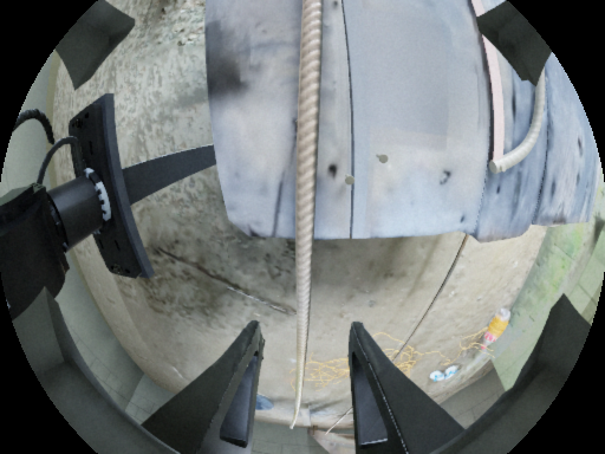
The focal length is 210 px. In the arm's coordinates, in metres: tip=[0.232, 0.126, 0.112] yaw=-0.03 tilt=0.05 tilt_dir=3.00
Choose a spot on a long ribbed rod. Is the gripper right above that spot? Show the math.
Long ribbed rod: at (307, 170)
Where the gripper would land: (311, 250)
Gap right in the picture ≈ -0.003 m
Gap up in the picture ≈ 0.061 m
Picture right, in the arm's axes = (cos(yaw), sin(yaw)) = (cos(-0.03), sin(-0.03)) = (1.000, -0.030)
Picture up, in the arm's axes = (-sin(yaw), cos(yaw)) = (0.030, 1.000)
Move = gap right * picture right + gap up * picture up = -0.003 * (1.000, -0.030) + 0.061 * (0.030, 1.000) = (-0.001, 0.061) m
Target = tip + move = (0.232, 0.126) + (-0.001, 0.061) = (0.231, 0.187) m
Distance to move = sqrt((-0.001)^2 + 0.061^2) = 0.061 m
Lined up (within 0.02 m)? 0.061 >= 0.02, so no
